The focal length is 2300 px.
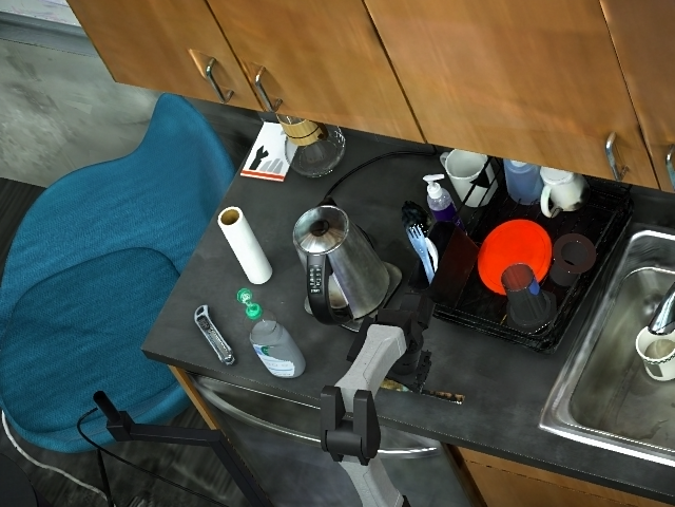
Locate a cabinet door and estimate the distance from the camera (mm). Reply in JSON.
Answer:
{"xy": [311, 48], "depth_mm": 4037}

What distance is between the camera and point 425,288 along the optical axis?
4.473 metres

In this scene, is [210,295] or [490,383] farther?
[210,295]

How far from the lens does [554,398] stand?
4358 millimetres

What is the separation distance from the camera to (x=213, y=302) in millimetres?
4744

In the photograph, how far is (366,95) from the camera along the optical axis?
4.094 m

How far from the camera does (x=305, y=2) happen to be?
391.8 cm

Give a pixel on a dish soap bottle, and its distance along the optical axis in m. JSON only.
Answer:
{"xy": [286, 359], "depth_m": 4.521}

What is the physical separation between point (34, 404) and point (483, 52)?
192.1cm

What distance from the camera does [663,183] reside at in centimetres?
390.8

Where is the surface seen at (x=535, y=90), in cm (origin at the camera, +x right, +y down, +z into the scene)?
(33.0, -27.2, 384.0)

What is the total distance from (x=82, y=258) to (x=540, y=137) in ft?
6.121

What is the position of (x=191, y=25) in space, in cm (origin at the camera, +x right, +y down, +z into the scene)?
(-26.4, -41.1, 415.3)

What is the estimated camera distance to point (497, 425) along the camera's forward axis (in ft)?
14.339

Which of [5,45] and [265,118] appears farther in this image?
[5,45]

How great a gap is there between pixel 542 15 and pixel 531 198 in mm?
949

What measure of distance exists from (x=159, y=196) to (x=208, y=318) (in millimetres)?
804

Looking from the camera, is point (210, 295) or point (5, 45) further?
point (5, 45)

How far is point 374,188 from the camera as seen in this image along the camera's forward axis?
4.786m
